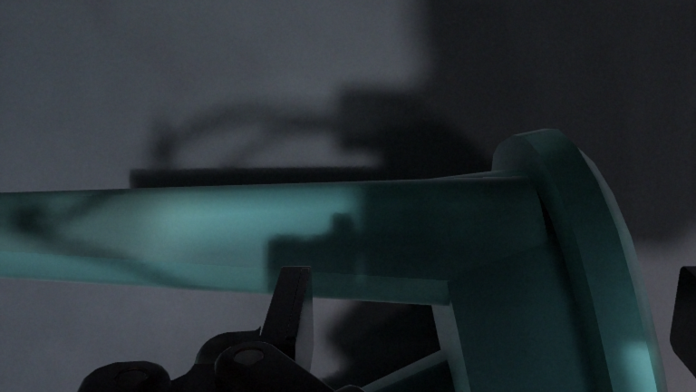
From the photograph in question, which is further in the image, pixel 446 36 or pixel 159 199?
pixel 446 36

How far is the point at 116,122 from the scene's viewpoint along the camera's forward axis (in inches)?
18.28

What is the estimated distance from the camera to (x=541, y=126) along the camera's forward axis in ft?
1.42

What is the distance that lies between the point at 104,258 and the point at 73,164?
9.49 inches

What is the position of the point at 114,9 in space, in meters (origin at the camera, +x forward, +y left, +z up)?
(0.467, 0.164, 0.131)

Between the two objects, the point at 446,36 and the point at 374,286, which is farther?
the point at 446,36

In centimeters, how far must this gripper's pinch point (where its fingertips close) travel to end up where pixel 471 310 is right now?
10.0

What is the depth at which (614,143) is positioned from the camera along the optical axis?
1.400 ft

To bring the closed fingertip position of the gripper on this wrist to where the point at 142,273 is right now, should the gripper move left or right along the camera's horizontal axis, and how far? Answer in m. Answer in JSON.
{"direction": "left", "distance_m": 0.114}

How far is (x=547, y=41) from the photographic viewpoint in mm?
433

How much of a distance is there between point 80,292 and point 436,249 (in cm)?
30.1

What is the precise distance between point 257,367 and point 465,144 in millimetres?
347

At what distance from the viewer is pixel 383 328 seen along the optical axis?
440mm

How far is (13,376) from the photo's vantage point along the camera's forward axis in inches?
18.42

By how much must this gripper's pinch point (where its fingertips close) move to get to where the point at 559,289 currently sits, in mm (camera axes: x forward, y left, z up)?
(98, -51, -16)

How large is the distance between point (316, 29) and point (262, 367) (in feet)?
1.21

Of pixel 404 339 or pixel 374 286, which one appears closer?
pixel 374 286

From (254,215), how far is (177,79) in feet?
0.77

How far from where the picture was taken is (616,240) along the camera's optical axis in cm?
25.3

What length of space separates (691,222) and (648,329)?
20.0 cm

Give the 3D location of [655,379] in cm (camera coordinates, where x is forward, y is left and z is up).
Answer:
(24.9, -11.5, -6.9)

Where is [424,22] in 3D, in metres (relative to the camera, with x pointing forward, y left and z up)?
(0.442, -0.051, 0.116)

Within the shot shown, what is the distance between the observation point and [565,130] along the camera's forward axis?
0.43 m

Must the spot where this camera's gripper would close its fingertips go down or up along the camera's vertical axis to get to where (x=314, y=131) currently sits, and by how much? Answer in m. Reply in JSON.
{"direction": "up", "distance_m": 0.065}

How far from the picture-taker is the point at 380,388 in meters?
0.39
